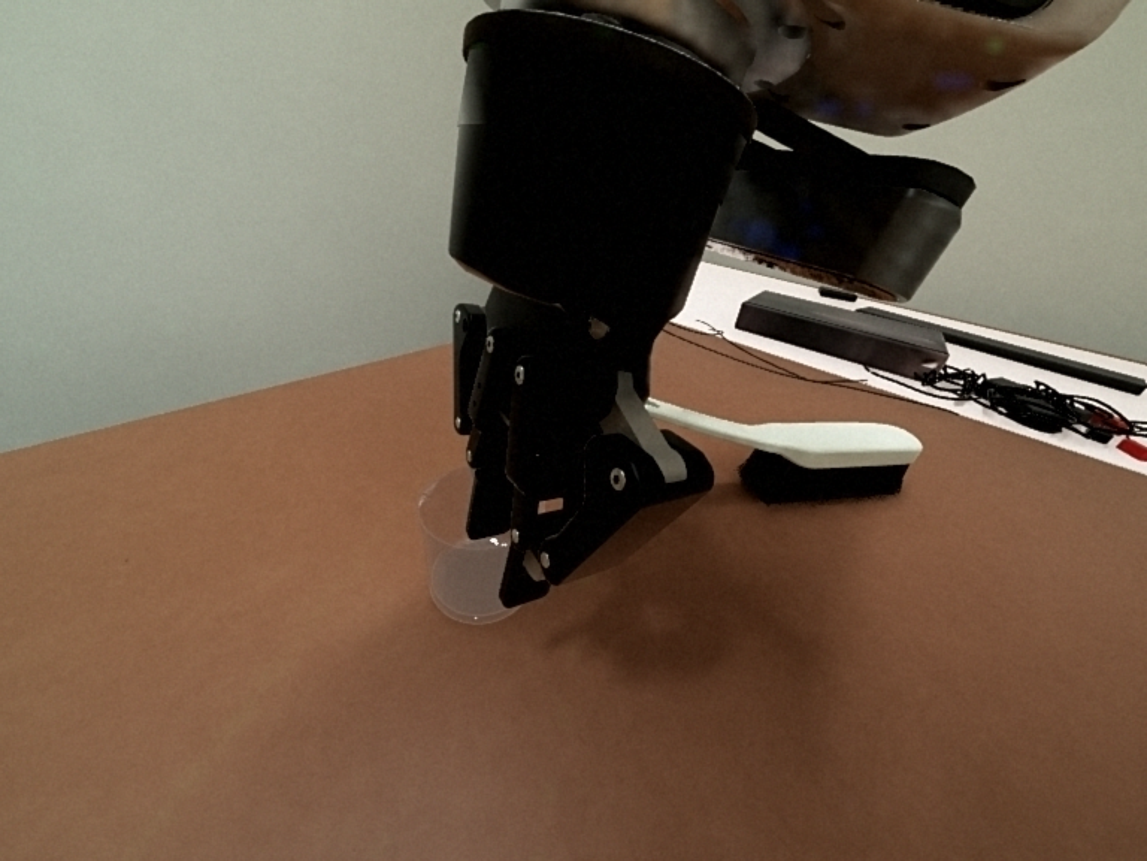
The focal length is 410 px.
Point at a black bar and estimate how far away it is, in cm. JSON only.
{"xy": [1093, 375], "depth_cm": 70.4}
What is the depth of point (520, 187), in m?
0.09
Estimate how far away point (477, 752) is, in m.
0.17
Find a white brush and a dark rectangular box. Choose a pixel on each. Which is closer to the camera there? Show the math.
White brush: pixel (805, 453), depth: about 29.6 cm
Dark rectangular box: pixel (834, 329), depth: about 64.5 cm
Depths: 29.6 < 64.5
Answer: white brush
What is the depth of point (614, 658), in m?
0.20
